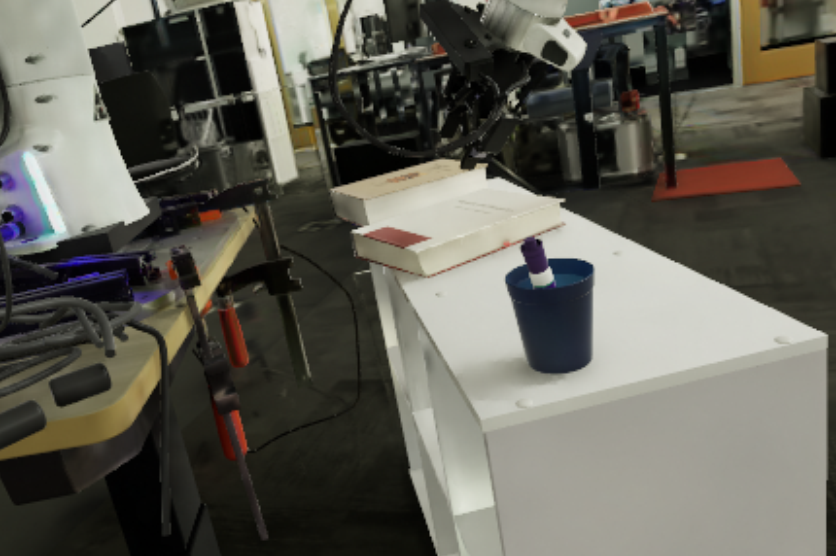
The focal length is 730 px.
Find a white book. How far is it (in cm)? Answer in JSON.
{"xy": [504, 216], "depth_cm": 98.5}
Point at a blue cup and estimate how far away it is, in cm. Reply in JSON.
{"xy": [562, 335], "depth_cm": 60.4}
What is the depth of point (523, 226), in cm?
99.7
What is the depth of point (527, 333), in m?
0.619
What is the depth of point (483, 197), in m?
1.117
